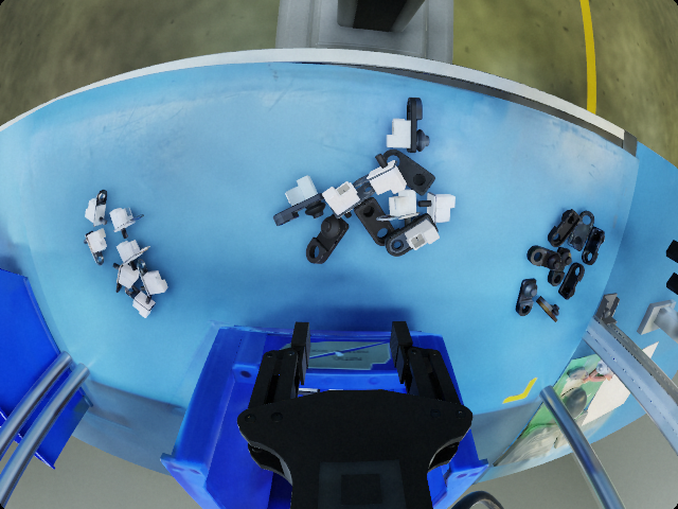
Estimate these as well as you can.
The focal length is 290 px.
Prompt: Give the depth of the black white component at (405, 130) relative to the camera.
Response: around 20.8 centimeters

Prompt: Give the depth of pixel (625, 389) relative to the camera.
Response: around 42.7 centimeters

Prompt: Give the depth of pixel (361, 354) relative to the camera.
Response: around 21.1 centimeters

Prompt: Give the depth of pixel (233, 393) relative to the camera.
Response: around 23.0 centimeters

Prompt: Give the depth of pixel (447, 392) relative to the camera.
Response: around 10.8 centimeters

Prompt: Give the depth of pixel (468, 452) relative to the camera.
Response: around 13.8 centimeters

